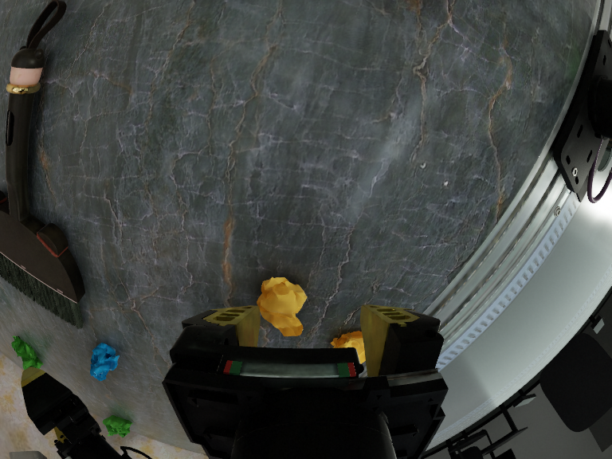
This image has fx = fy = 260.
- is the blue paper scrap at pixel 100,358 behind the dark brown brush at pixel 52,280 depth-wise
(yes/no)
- Yes
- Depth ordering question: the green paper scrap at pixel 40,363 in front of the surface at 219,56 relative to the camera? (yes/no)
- No
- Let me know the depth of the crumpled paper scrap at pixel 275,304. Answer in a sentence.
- The crumpled paper scrap at pixel 275,304 is at a depth of 17.1 centimeters.
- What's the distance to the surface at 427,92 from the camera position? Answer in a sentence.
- The distance between the lens and the surface at 427,92 is 13.9 centimeters.
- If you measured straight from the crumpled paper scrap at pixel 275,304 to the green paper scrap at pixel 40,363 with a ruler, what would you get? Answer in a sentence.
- The distance separating the crumpled paper scrap at pixel 275,304 and the green paper scrap at pixel 40,363 is roughly 47.0 centimeters.
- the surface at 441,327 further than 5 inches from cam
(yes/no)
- Yes
